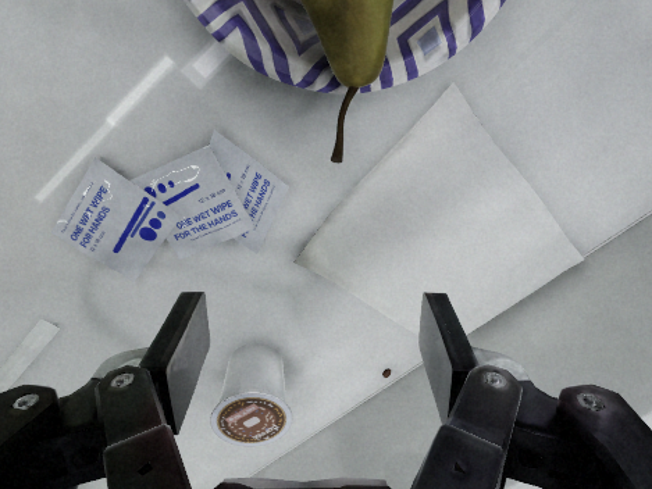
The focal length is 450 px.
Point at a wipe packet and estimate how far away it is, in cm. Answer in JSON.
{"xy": [207, 207], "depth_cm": 25.1}
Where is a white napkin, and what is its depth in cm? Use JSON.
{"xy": [423, 218], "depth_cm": 27.1}
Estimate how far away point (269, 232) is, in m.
0.267
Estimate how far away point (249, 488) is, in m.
0.081
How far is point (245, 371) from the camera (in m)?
0.282
